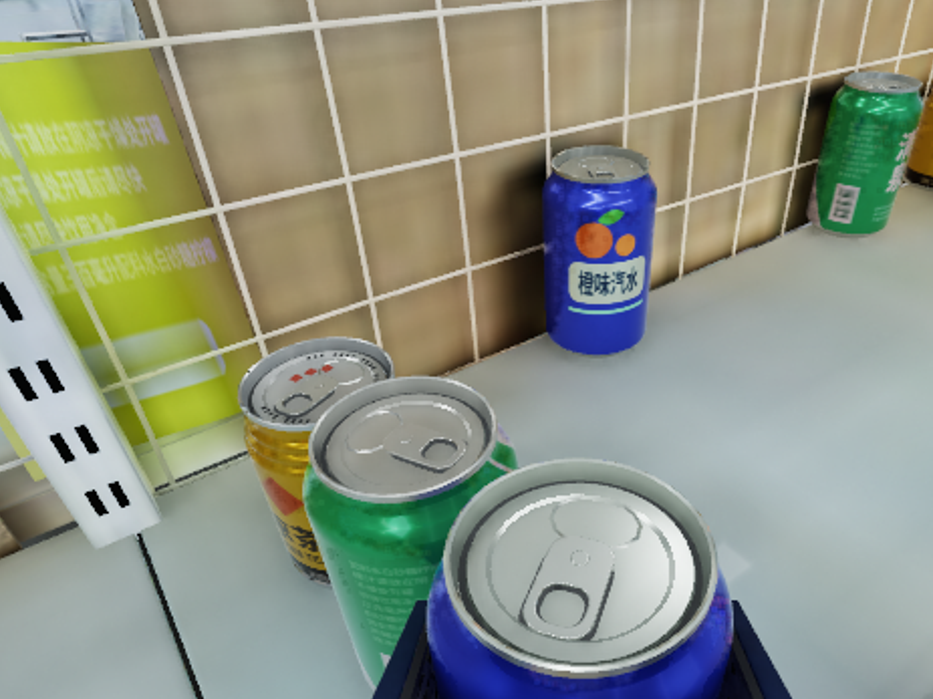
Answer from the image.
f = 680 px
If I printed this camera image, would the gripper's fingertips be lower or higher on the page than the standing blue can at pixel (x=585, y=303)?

Lower

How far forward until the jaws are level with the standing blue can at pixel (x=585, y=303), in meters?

0.258 m

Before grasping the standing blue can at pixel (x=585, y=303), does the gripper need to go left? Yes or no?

No

